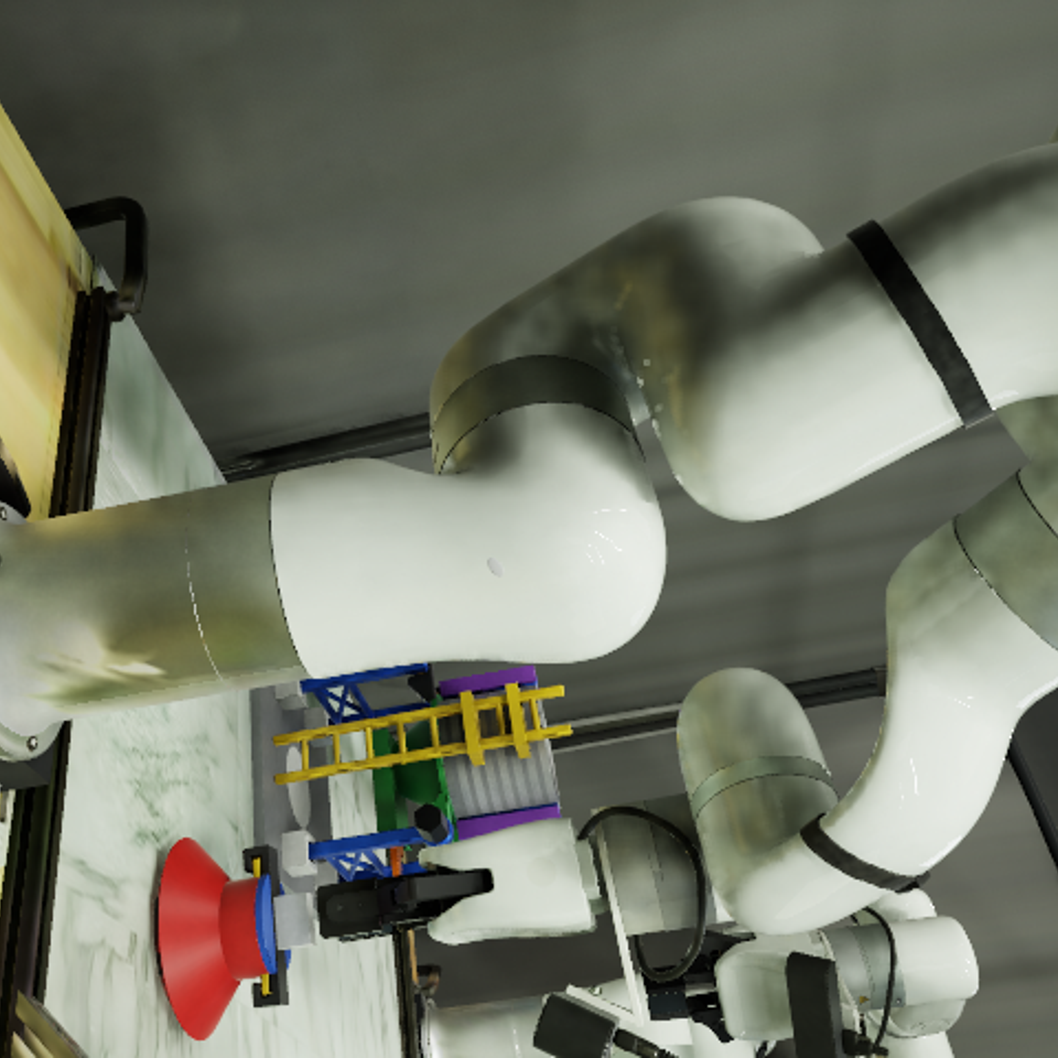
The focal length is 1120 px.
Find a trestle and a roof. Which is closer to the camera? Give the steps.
Trestle: at (351, 845), depth ≈ 95.7 cm
Roof: at (201, 933), depth ≈ 69.9 cm
Comparison: 69.9 < 95.7
Closer to the camera: roof
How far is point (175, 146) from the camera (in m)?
0.92
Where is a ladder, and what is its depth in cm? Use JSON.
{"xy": [384, 761], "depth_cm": 96.3}
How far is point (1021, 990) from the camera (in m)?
1.55
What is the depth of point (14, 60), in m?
0.85
